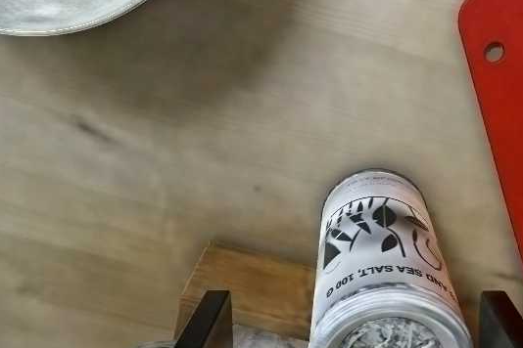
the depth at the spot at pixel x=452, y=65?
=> 241 millimeters
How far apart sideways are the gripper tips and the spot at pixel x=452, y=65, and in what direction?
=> right 43 millimeters
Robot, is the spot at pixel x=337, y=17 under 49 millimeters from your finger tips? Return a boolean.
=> false
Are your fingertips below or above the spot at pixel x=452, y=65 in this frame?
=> below
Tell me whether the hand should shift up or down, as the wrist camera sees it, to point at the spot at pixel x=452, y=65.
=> up
